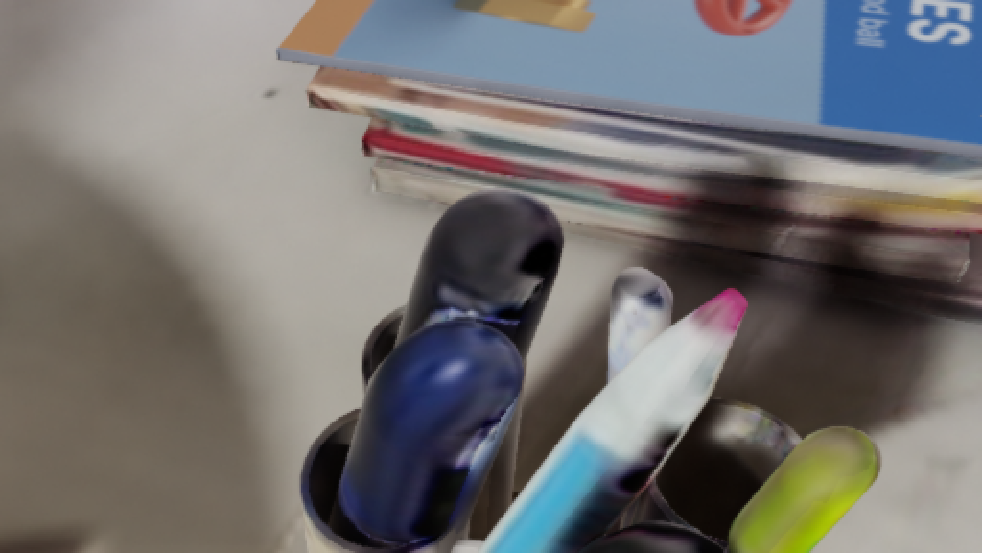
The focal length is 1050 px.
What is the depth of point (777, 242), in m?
0.334
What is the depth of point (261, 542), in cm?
27.4
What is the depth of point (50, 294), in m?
0.325
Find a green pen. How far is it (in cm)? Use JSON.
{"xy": [794, 523], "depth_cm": 12.0}
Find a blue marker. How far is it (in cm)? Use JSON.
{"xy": [434, 419], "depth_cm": 13.9}
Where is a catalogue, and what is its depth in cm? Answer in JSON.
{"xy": [388, 144], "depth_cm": 34.4}
